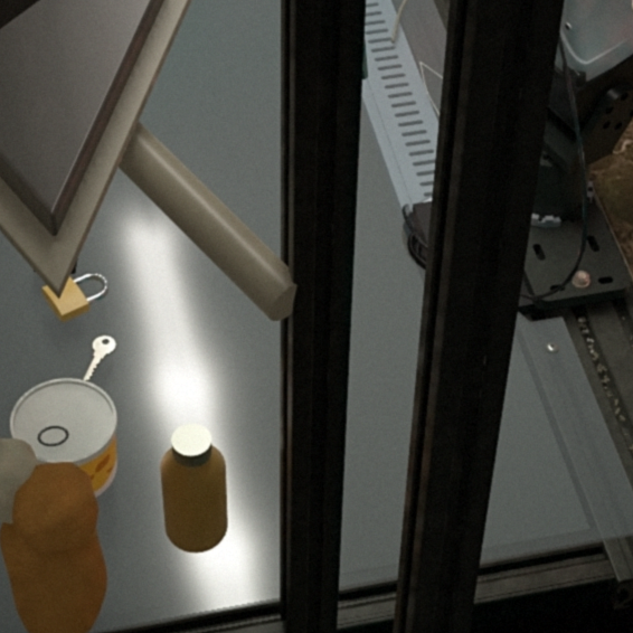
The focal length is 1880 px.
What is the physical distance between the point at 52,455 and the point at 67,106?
1.076ft

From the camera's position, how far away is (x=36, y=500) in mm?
1041

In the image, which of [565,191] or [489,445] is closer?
[489,445]

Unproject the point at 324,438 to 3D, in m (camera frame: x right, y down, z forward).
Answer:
(0.004, 0.065, 1.001)

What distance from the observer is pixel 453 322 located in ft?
2.372

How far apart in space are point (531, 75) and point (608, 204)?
77.3 cm

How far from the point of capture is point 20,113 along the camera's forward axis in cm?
89.7

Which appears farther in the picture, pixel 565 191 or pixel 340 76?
pixel 565 191

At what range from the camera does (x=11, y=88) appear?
908mm

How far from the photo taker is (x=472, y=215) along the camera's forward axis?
678 millimetres

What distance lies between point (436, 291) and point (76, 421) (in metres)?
0.489

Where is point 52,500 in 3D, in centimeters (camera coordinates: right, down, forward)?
(-14.7, 10.2, 104.2)

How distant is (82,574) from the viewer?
1.076m

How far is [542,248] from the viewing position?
1332 millimetres

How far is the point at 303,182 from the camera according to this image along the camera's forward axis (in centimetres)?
83.9

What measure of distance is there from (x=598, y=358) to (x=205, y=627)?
13.55 inches

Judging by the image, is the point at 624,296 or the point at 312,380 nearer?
the point at 312,380
